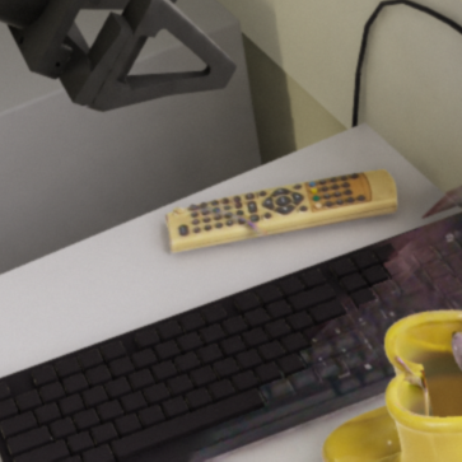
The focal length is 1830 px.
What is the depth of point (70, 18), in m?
0.890
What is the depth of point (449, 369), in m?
1.255
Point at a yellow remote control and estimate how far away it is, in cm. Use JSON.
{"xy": [205, 231], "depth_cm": 152.2}
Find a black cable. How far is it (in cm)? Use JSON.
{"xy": [453, 26], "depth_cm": 140.8}
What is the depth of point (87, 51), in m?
0.911
